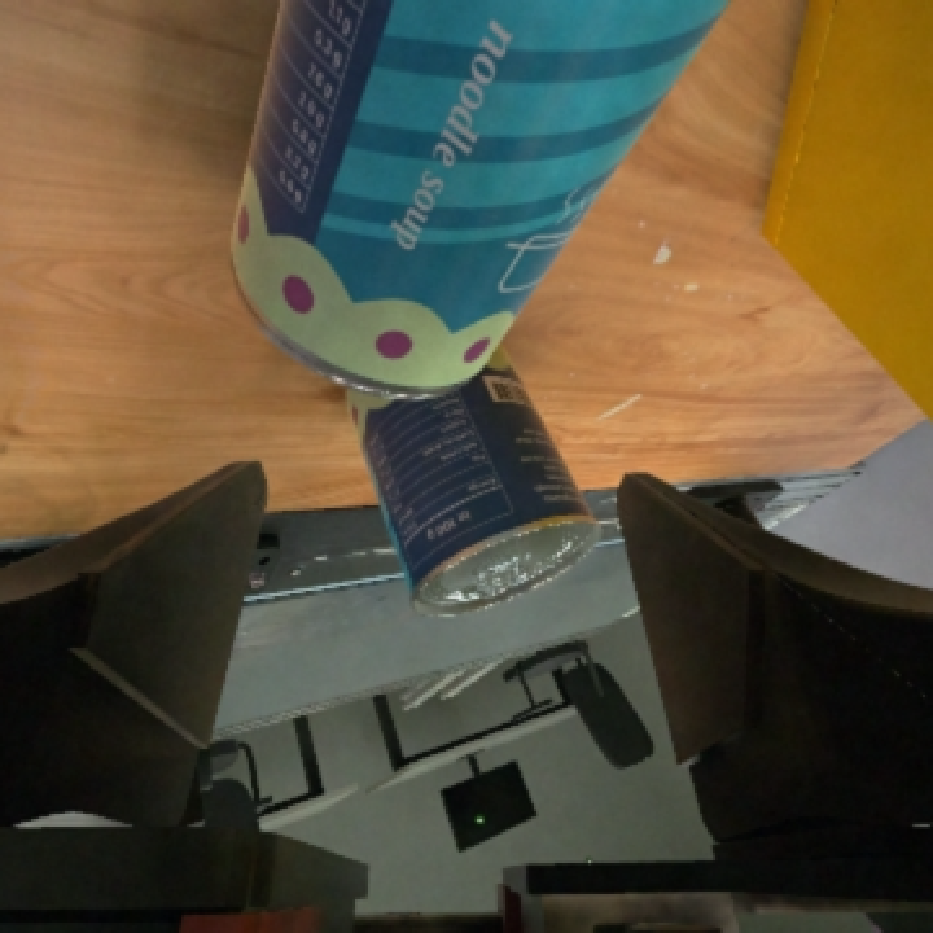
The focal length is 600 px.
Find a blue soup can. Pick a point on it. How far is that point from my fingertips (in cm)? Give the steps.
Where the fingertips would meet: pixel (443, 463), depth ~ 14.2 cm
Blue soup can: pixel (462, 504), depth ~ 22.6 cm
Ahead = object depth - fingertip depth = 22.6 - 14.2 = 8.4 cm
Right of the fingertips ~ 0.6 cm
Down from the fingertips ~ 1.5 cm
Straight-line distance = sqrt(ahead**2 + right**2 + down**2) = sqrt(8.4**2 + 0.6**2 + 1.5**2) = 8.6 cm
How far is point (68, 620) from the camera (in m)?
0.078
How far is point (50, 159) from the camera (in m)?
0.165
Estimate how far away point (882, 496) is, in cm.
82.4
